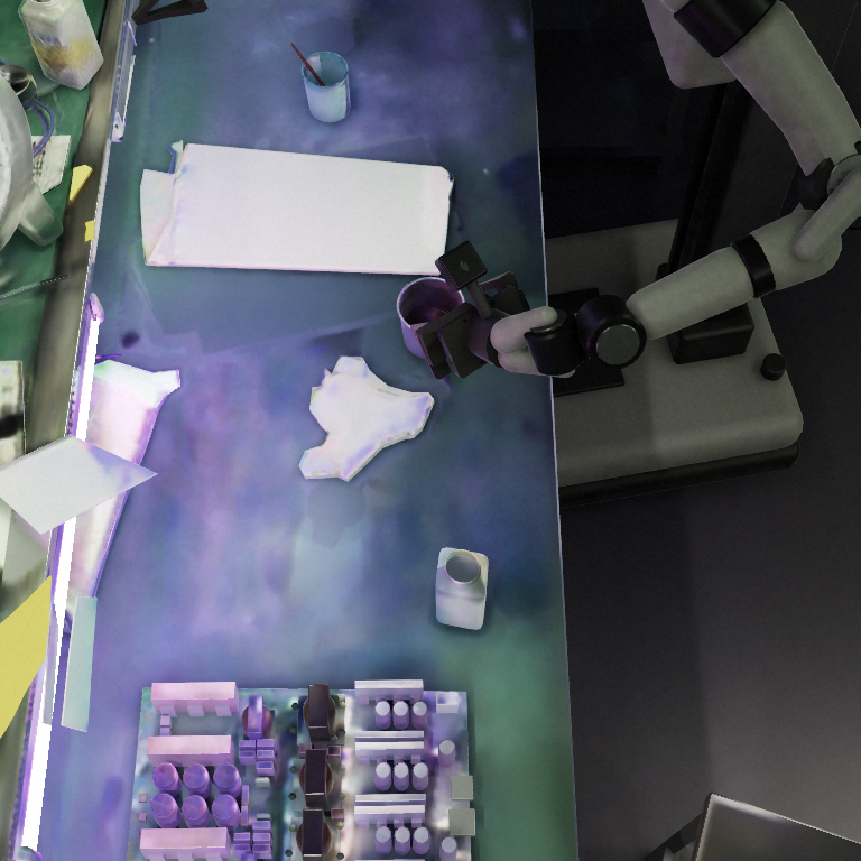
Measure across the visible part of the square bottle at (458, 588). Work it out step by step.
Real size ≈ 5.3 cm
Edge pixels: (436, 586), (486, 591)
Size in the image = √((486 − 436)² + (591 − 586)²) = 50 px
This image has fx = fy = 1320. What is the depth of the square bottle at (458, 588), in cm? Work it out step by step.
Depth = focal length × real size / size in the image = 1320 × 5.3 / 50 = 139.9 cm
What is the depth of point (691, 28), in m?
1.30
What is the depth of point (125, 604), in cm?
147.1
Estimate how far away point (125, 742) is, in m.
1.40
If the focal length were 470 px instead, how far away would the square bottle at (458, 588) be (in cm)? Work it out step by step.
Depth = focal length × real size / size in the image = 470 × 5.3 / 50 = 49.8 cm
